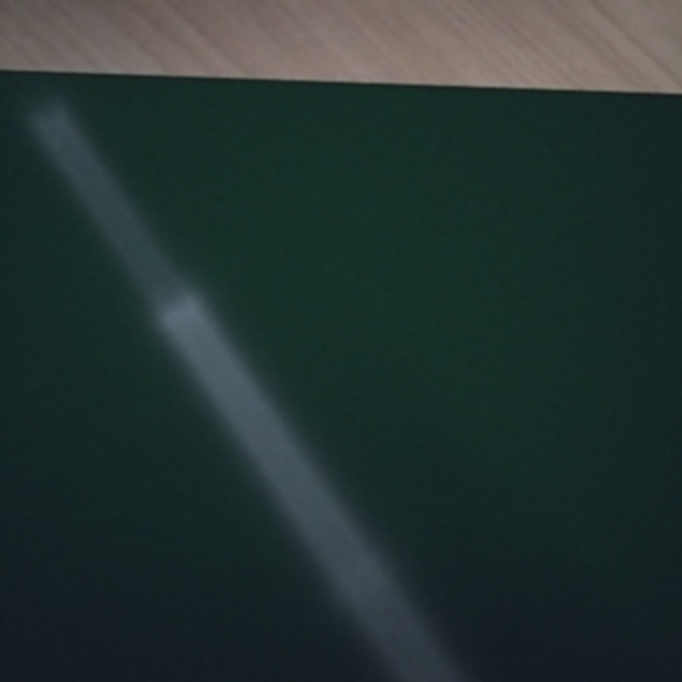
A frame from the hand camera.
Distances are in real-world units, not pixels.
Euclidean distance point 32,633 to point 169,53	16.8 centimeters
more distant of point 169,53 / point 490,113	point 169,53
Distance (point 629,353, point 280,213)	3.2 centimeters
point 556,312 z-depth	6.2 centimeters
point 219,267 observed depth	6.4 centimeters
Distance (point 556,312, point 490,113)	2.3 centimeters
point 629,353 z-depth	6.0 centimeters
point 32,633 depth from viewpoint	4.9 centimeters
